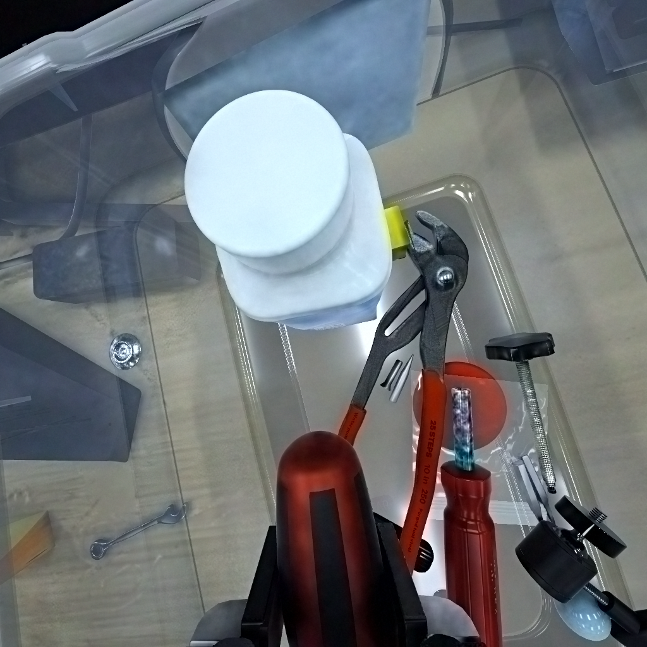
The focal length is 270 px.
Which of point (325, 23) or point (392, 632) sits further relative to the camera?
point (325, 23)

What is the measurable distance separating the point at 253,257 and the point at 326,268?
0.95 inches

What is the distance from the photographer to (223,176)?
0.062 m

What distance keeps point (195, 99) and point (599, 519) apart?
0.285 meters

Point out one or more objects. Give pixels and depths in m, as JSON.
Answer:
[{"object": "long thumb screw", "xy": [527, 343], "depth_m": 0.155}]

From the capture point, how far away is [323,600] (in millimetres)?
69

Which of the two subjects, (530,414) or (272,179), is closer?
(272,179)

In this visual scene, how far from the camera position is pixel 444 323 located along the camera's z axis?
178 mm

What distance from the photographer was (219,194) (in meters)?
0.062

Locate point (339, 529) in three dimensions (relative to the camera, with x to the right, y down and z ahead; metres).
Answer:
(0.004, 0.055, 0.072)

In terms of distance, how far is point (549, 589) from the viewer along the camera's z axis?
148 millimetres

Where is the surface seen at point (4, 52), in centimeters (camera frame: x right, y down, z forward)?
(-16.3, -13.9, 13.9)

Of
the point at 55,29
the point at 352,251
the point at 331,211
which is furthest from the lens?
the point at 55,29

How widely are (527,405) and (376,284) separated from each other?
15.4cm

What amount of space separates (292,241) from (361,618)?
3.82 inches

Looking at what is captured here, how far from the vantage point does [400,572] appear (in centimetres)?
7.8

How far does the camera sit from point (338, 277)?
0.267 ft

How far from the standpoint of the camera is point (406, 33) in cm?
10.2
